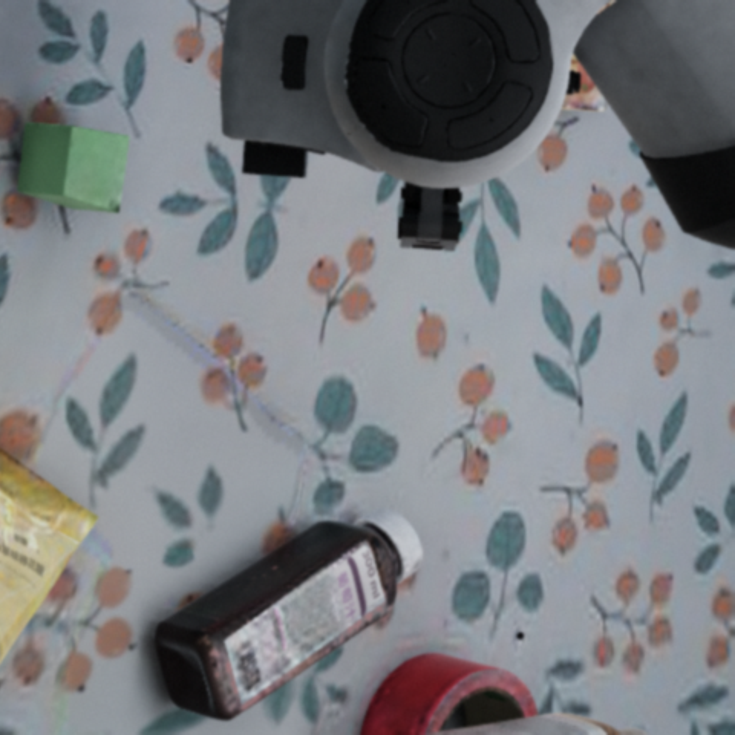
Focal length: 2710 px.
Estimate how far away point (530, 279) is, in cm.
155.4
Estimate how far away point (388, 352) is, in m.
1.487
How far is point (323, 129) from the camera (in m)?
1.055
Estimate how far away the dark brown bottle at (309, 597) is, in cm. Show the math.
True size ≈ 14.8 cm
Opposite edges: (166, 688), (394, 544)
Size in pixels = √((394 - 166)² + (688 - 544)²) = 270 px
Depth = focal length · true size / size in pixels = 2710 · 14.8 / 270 = 148.5 cm
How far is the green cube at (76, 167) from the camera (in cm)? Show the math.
True size ≈ 5.1 cm
Opposite edges: (21, 161), (125, 174)
Size in pixels = √((125 - 21)² + (174 - 161)²) = 105 px
Depth = focal length · true size / size in pixels = 2710 · 5.1 / 105 = 131.6 cm
